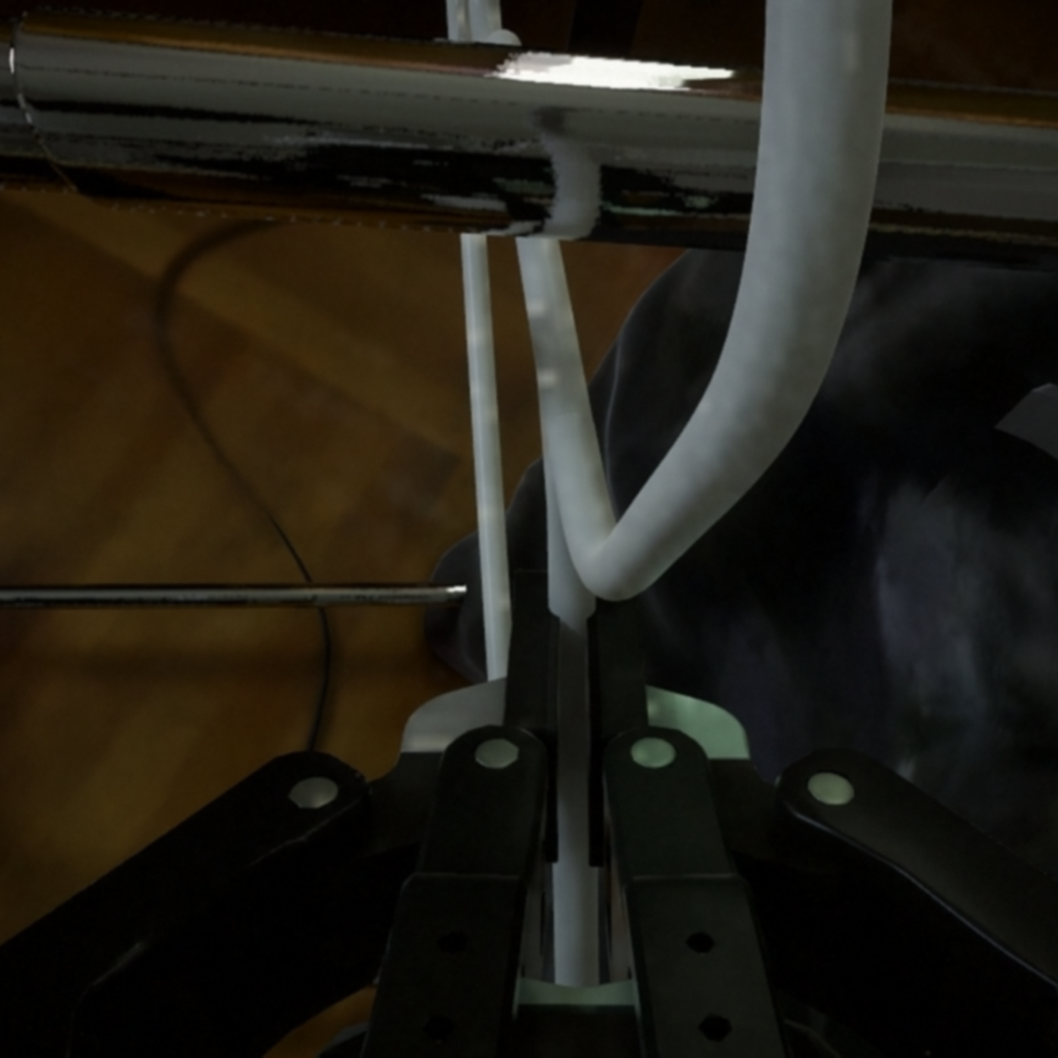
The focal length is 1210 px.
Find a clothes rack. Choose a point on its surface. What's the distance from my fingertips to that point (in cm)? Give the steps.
Where the fingertips would meet: at (572, 630), depth ~ 18.0 cm
Clothes rack: at (335, 91), depth ~ 13.0 cm
Ahead = object depth - fingertip depth = 13.0 - 18.0 = -5.0 cm
Right of the fingertips ~ -2.5 cm
Down from the fingertips ~ -6.2 cm
Straight-line distance = sqrt(ahead**2 + right**2 + down**2) = sqrt((-5.0)**2 + (-2.5)**2 + (-6.2)**2) = 8.3 cm
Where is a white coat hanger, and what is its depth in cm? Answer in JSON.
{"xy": [817, 274], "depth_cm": 6.7}
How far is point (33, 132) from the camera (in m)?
0.128
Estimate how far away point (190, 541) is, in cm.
97.5
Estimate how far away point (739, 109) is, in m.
0.136
